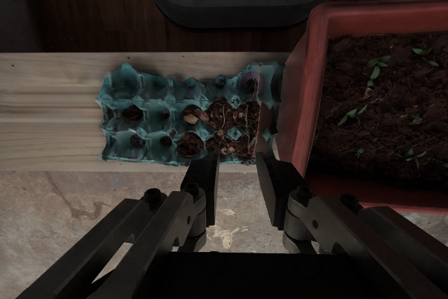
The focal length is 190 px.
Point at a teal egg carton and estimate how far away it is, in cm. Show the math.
Location: (154, 113)
Endpoints: (103, 114), (274, 114)
Span in pixels = 274 - 103 = 171 px
Actual span ≈ 28.2 cm
Distance = focal length · actual span / span in pixels = 190 · 28.2 / 171 = 31.3 cm
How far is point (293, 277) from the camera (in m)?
0.040
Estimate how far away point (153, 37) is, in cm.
75.3
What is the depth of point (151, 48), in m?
0.765
